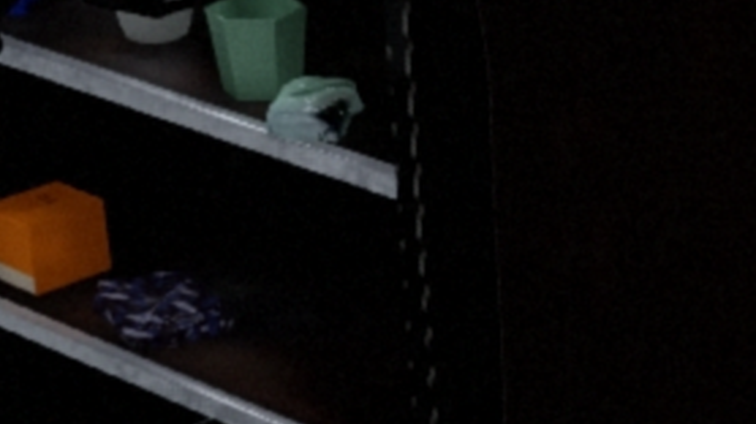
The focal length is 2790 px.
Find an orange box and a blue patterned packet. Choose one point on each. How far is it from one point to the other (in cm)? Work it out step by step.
Orange box: at (53, 229), depth ≈ 285.2 cm
Blue patterned packet: at (180, 308), depth ≈ 278.5 cm
Offset in the image plane ≈ 16.8 cm
Depth offset = 285.2 - 278.5 = 6.7 cm
Total distance = sqrt(offset in the image plane^2 + depth offset^2) = sqrt(16.8^2 + 6.7^2) = 18.1 cm
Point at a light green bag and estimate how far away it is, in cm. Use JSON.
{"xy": [295, 110], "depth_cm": 241.7}
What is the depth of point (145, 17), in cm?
264.4
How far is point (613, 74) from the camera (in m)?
2.20
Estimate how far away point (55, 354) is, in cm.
304.9
